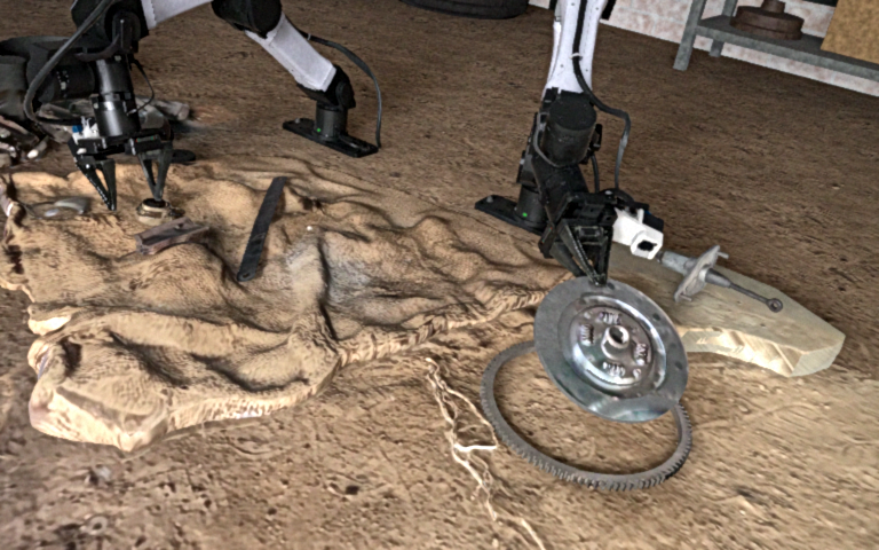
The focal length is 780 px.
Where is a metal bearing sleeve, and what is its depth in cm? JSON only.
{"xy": [148, 207], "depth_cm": 112.0}
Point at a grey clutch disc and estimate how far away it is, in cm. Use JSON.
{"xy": [625, 355], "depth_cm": 83.7}
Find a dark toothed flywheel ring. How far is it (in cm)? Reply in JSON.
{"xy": [488, 409], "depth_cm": 88.0}
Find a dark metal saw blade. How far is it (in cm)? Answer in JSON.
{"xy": [247, 256], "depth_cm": 108.7}
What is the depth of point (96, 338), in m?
0.816
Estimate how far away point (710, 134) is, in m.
2.009
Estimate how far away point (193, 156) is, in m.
1.377
